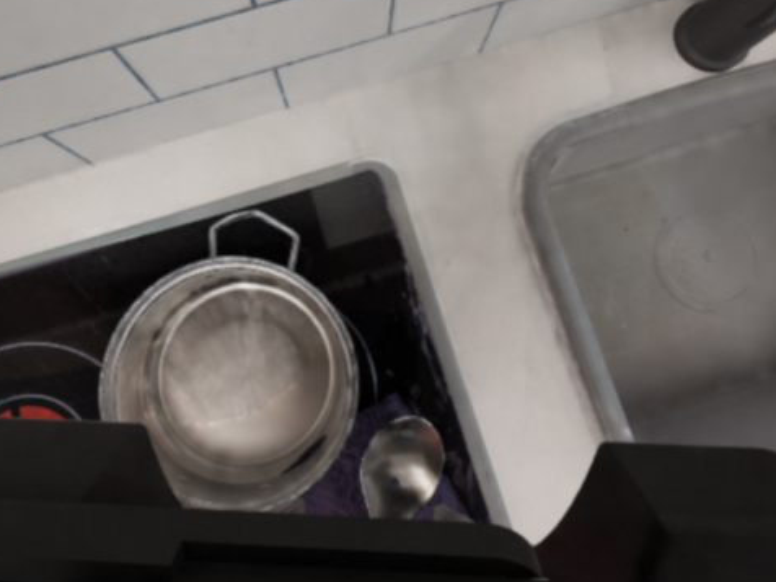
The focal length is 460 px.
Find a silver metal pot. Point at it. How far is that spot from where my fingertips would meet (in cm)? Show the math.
Where the fingertips would meet: pixel (368, 512), depth ≈ 14.8 cm
Silver metal pot: pixel (201, 341), depth ≈ 20.9 cm
Forward = object depth − fingertip depth = 20.9 − 14.8 = 6.1 cm
Right of the fingertips ≈ -7.4 cm
Down from the fingertips ≈ -4.4 cm
Distance = √(forward² + right² + down²) = √(6.1² + (-7.4)² + (-4.4)²) = 10.6 cm
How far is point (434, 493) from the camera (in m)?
0.190
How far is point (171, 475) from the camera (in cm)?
18.6
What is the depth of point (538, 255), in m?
0.215
